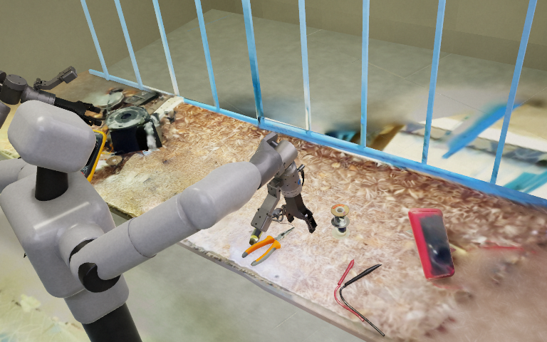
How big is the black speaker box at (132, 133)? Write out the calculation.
Physical span ≈ 17.4 cm
Opposite edges: (125, 106), (138, 151)
Span in pixels = √((138 - 125)² + (151 - 106)²) = 47 px
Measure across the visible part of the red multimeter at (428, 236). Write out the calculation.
Physical span ≈ 19.2 cm
Opposite edges: (419, 208), (443, 278)
Span in pixels = √((443 - 419)² + (278 - 208)²) = 74 px
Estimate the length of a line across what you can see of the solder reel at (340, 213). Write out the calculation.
Physical span ≈ 6.7 cm
Opposite edges: (340, 203), (340, 227)
Span in pixels = 227 - 203 = 24 px
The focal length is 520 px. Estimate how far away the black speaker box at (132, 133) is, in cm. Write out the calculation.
Distance = focal length × physical span / span in pixels = 520 × 17.4 / 47 = 192.5 cm
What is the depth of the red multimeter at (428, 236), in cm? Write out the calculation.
Distance = focal length × physical span / span in pixels = 520 × 19.2 / 74 = 134.9 cm
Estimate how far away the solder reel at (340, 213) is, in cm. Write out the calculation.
Distance = focal length × physical span / span in pixels = 520 × 6.7 / 24 = 145.2 cm
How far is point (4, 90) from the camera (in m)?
1.529
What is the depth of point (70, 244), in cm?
109.9
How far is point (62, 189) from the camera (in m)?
1.188
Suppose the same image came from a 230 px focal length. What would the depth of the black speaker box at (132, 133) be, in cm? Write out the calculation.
Distance = focal length × physical span / span in pixels = 230 × 17.4 / 47 = 85.1 cm
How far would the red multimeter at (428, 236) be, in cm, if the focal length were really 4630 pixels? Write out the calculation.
Distance = focal length × physical span / span in pixels = 4630 × 19.2 / 74 = 1201.3 cm
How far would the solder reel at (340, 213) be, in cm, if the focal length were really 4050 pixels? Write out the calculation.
Distance = focal length × physical span / span in pixels = 4050 × 6.7 / 24 = 1130.6 cm
